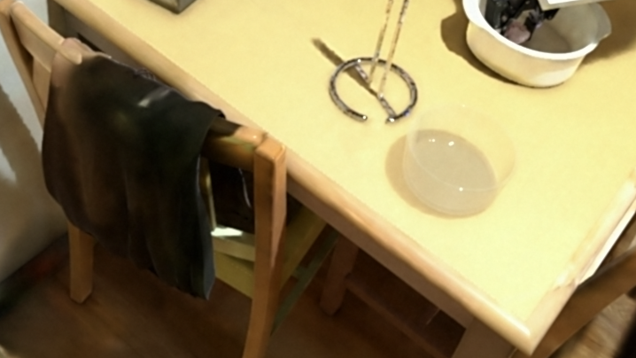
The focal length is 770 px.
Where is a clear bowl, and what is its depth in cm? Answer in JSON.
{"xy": [464, 151], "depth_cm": 111.0}
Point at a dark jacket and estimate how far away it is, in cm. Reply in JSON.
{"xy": [131, 160], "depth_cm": 100.3}
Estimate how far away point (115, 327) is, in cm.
169.0
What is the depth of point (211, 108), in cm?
96.1
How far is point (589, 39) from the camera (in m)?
1.232
